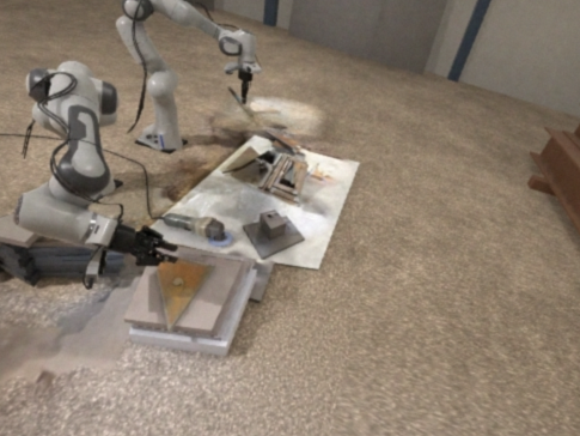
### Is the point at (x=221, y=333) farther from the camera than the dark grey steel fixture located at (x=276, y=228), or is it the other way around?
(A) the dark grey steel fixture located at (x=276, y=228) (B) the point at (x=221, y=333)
A

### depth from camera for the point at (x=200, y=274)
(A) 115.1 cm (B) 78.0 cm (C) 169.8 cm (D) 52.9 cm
A

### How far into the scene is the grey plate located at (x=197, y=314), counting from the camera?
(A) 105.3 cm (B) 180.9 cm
A

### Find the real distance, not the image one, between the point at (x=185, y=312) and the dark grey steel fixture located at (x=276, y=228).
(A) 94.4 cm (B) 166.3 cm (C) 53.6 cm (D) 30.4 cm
C

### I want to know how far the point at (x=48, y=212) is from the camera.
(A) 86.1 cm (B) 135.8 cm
A

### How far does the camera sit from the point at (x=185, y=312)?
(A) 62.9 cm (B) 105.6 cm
B

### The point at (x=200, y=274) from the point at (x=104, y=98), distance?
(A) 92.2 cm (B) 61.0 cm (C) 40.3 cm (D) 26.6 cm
B

